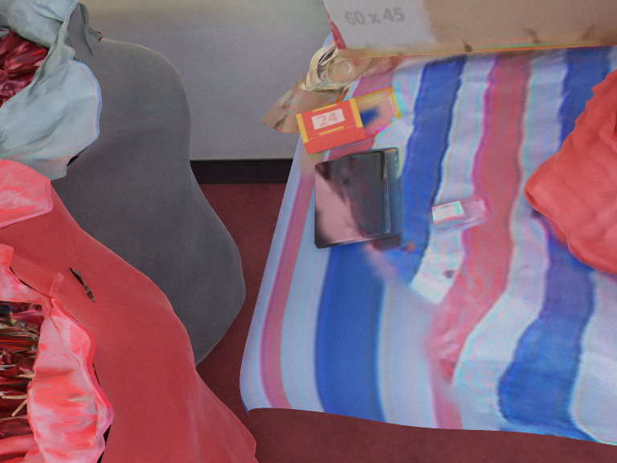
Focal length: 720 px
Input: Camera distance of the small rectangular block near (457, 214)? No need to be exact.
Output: Approximately 90 centimeters.
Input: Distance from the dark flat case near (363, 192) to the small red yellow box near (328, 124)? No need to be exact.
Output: roughly 13 centimeters
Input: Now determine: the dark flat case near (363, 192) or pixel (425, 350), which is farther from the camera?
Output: The dark flat case near (363, 192), I'd say.
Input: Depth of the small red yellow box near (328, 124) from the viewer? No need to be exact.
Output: Depth: 103 centimeters.
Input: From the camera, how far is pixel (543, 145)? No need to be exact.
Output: Its depth is about 95 centimeters.
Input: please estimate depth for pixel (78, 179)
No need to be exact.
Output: The depth is 105 centimeters.
